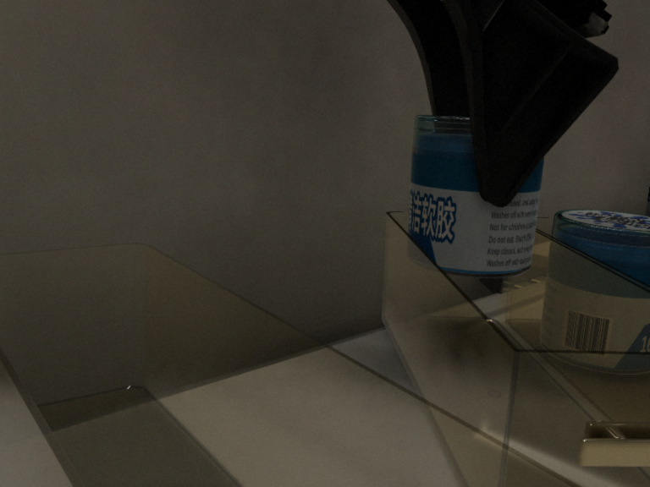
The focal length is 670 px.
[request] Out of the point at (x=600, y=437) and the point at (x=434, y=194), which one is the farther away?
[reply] the point at (x=434, y=194)
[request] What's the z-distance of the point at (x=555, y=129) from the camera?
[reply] 0.301 meters
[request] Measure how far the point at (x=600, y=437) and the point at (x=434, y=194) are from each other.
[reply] 0.156 meters
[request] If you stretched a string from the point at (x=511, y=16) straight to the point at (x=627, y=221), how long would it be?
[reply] 0.133 meters
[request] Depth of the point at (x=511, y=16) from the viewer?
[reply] 0.293 meters
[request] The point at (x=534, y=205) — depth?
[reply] 0.328 meters
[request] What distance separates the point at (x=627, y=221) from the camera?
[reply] 0.355 meters
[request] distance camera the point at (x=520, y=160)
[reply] 0.309 meters
